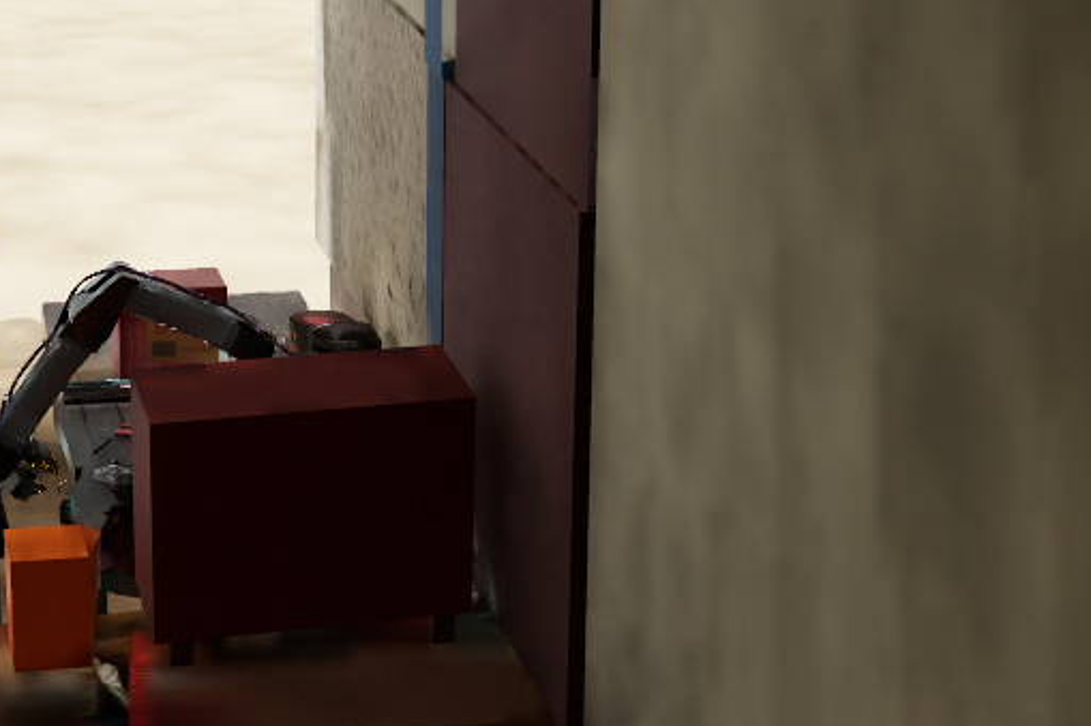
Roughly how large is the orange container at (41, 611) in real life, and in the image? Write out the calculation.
Physical size ≈ 18.8 cm
Edges: (53, 527), (53, 669)
Size in pixels = 669 − 527 = 142 px
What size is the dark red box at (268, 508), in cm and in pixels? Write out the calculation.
Physical size ≈ 44.6 cm
Edges: (133, 519), (473, 492)
Size in pixels = √((473 − 133)² + (519 − 492)²) = 341 px
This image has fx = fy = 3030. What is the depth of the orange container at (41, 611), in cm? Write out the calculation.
Distance from the camera = focal length × physical size / size in pixels = 3030 × 18.8 / 142 = 401.2 cm
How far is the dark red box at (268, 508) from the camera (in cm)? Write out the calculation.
Distance from the camera = focal length × physical size / size in pixels = 3030 × 44.6 / 341 = 396.3 cm
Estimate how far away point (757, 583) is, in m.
2.97
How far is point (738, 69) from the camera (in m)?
2.93
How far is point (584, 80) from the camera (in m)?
3.48
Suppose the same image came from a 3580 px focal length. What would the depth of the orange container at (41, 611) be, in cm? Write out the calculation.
Distance from the camera = focal length × physical size / size in pixels = 3580 × 18.8 / 142 = 474.0 cm
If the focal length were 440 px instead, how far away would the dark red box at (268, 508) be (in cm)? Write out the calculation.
Distance from the camera = focal length × physical size / size in pixels = 440 × 44.6 / 341 = 57.5 cm
